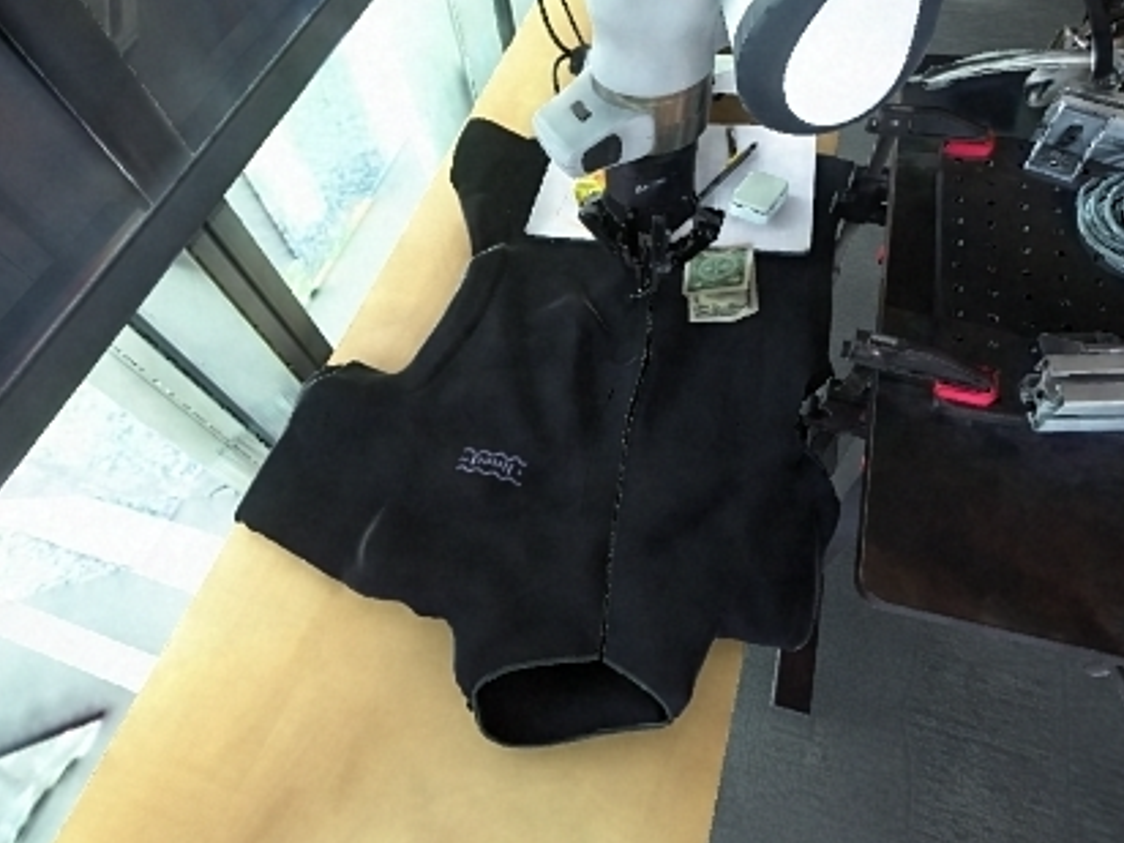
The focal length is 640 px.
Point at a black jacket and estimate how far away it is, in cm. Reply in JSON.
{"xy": [587, 544], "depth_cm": 51.2}
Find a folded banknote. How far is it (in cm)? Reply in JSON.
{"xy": [713, 279], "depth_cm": 63.4}
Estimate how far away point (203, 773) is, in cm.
49.3
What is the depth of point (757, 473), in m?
0.542
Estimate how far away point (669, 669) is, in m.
0.432
